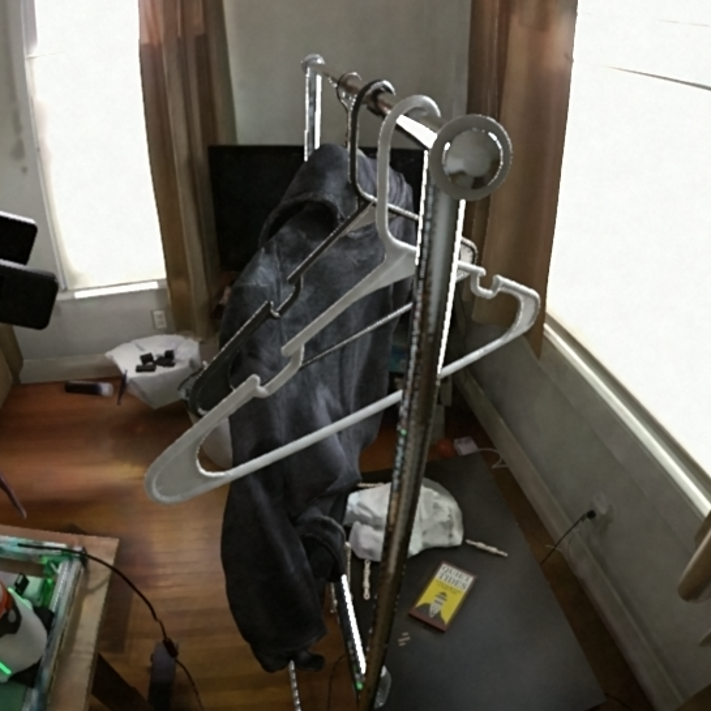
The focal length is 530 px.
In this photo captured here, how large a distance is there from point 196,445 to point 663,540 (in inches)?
59.62

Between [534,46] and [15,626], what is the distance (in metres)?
1.890

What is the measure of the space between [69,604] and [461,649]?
890 millimetres

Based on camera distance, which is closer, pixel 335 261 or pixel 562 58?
pixel 335 261

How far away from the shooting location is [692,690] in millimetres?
1147

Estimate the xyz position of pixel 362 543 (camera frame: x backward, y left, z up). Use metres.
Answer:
(-1.382, -0.019, -0.515)

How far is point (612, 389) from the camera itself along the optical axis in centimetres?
144.4

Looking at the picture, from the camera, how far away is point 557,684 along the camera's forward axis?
1039 millimetres

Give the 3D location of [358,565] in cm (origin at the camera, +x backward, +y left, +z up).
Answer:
(-135.2, -0.8, -56.9)

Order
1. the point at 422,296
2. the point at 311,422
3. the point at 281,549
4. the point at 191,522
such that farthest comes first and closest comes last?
the point at 191,522
the point at 281,549
the point at 311,422
the point at 422,296

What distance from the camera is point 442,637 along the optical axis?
3.842 ft

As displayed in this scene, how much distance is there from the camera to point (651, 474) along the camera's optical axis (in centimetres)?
127.8

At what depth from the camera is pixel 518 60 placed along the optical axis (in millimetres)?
1362

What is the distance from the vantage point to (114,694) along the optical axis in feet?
2.968

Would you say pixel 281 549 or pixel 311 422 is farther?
pixel 281 549

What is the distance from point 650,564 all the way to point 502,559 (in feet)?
1.671

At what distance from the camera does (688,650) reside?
3.898 ft

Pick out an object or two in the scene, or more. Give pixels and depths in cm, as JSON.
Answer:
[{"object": "black hanger", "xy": [201, 395], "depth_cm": 39.1}, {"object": "clothes rack", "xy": [474, 140], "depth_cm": 21.6}, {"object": "yellow book", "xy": [432, 612], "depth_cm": 121.1}]
